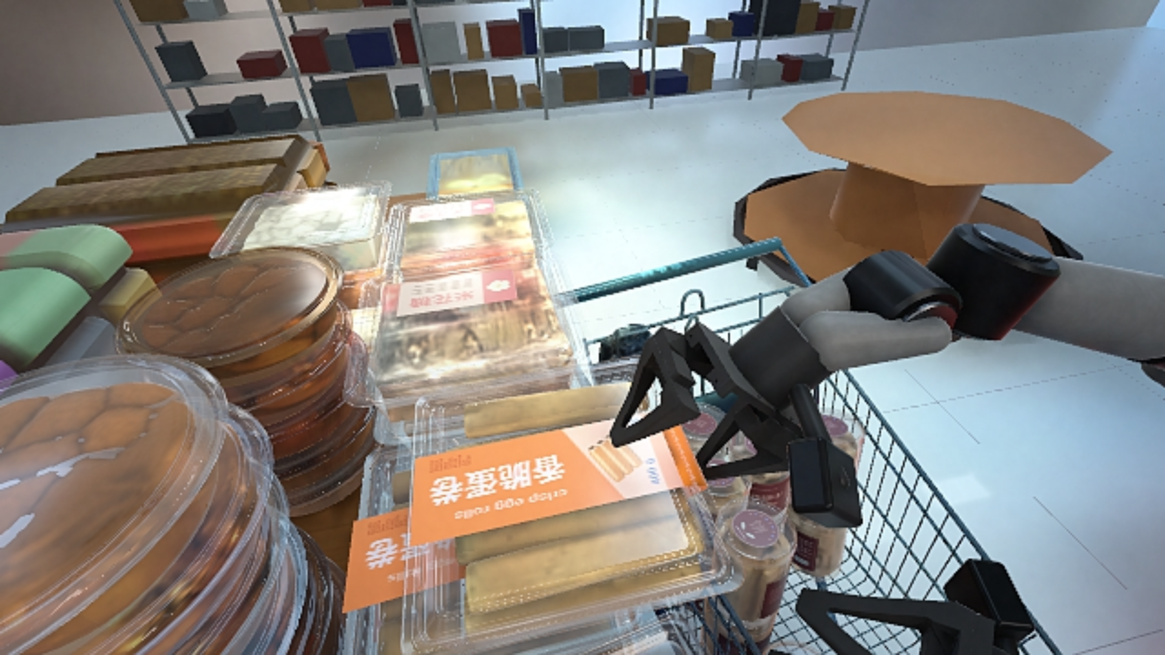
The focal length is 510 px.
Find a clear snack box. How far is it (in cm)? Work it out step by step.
Position in the image: (488, 328)
Edges: (346, 370), (573, 287)
Apparent size = √((573 - 346)² + (370 - 287)²) = 242 px
True size ≈ 24.0 cm
Distance = focal length × true size / apparent size = 510 × 24.0 / 242 = 50.6 cm
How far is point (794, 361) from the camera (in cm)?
32.4
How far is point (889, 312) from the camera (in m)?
0.312
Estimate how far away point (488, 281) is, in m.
0.569
